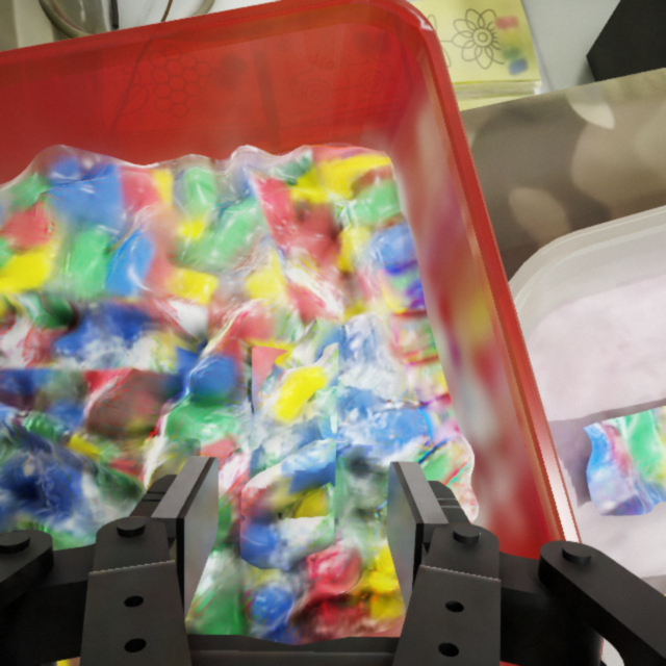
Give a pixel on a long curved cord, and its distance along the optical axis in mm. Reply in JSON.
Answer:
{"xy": [71, 32], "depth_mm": 456}

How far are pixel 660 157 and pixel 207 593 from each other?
227 mm

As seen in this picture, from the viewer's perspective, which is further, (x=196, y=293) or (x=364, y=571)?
(x=196, y=293)

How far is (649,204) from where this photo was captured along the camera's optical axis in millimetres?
227

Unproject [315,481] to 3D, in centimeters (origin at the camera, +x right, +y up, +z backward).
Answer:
(-0.5, -4.5, -17.8)

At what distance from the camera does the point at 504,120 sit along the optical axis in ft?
0.770

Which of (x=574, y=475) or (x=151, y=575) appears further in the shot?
(x=574, y=475)

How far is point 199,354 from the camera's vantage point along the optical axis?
0.661 ft

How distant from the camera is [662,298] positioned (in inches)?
8.03

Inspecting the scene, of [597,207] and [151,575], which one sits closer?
[151,575]

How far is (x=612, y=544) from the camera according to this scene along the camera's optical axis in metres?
0.190

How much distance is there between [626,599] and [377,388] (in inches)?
4.15

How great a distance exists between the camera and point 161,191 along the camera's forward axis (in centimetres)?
20.7

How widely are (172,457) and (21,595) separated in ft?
0.258

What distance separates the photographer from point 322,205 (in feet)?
0.667

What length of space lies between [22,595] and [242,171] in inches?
6.10

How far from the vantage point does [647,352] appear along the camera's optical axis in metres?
0.197

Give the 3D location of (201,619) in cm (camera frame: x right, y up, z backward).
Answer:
(-3.8, -8.3, -17.1)
